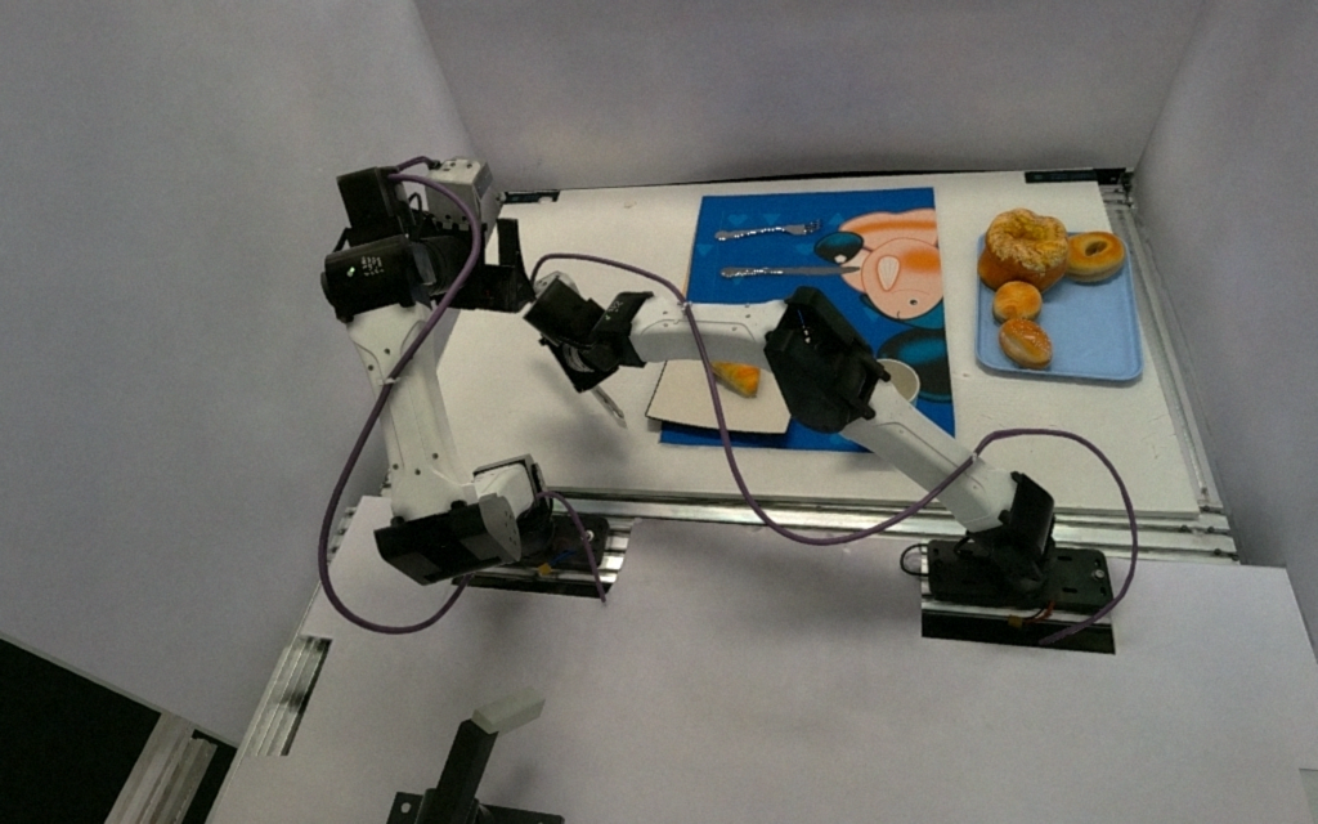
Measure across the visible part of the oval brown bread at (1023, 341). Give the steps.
Physical size ≈ 8.5 cm
Opposite edges: (1005, 323), (1047, 365)
Size in pixels = √((1047 - 1005)² + (365 - 323)²) = 59 px
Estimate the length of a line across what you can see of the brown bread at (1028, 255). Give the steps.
Physical size ≈ 12.5 cm
Opposite edges: (984, 242), (1066, 267)
Size in pixels = √((1066 - 984)² + (267 - 242)²) = 86 px
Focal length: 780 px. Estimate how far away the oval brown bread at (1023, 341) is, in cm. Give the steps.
Depth = focal length · physical size / size in pixels = 780 · 8.5 / 59 = 112.4 cm
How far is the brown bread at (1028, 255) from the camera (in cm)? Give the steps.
Depth = focal length · physical size / size in pixels = 780 · 12.5 / 86 = 113.4 cm
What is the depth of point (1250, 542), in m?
0.969
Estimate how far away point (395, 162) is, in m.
1.276
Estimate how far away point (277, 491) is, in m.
1.029
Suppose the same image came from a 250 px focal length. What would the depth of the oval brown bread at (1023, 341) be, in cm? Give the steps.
Depth = focal length · physical size / size in pixels = 250 · 8.5 / 59 = 36.0 cm
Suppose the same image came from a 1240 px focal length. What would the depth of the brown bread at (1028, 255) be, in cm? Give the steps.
Depth = focal length · physical size / size in pixels = 1240 · 12.5 / 86 = 180.2 cm
